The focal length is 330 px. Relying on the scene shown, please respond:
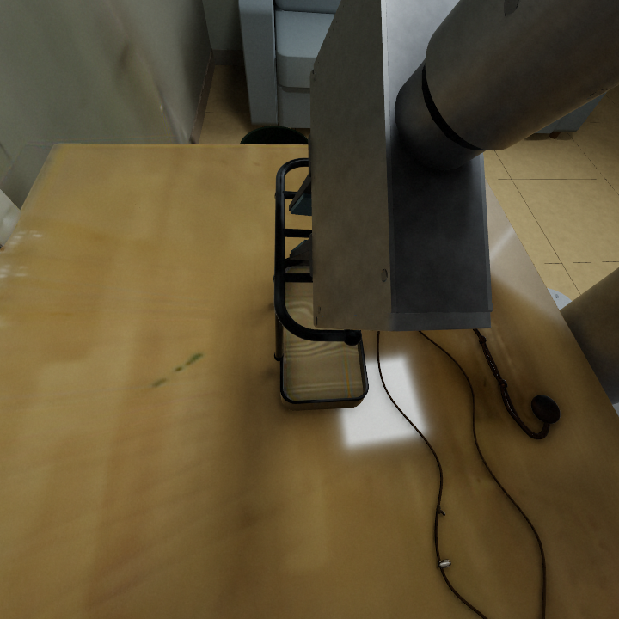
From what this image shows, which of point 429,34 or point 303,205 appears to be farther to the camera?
point 303,205

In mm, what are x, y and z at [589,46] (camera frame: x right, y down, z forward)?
(55, -52, 60)

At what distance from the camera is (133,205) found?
0.531 meters

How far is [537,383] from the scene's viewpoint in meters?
0.409

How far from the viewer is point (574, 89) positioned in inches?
2.73

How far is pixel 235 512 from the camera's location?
0.335 meters

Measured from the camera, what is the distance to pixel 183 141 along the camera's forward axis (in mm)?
1571

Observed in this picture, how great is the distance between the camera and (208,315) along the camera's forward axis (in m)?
0.439

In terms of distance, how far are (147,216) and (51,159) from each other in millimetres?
227

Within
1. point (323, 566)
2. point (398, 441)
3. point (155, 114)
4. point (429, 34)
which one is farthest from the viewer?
point (155, 114)

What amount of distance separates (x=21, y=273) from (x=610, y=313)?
772mm

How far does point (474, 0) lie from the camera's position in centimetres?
7.2

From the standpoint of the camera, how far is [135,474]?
349 mm

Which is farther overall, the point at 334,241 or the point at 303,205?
the point at 303,205

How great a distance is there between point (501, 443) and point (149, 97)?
146.3cm

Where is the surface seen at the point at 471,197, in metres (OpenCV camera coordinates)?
(0.062, -0.043, 0.120)

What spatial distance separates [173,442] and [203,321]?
0.143 meters
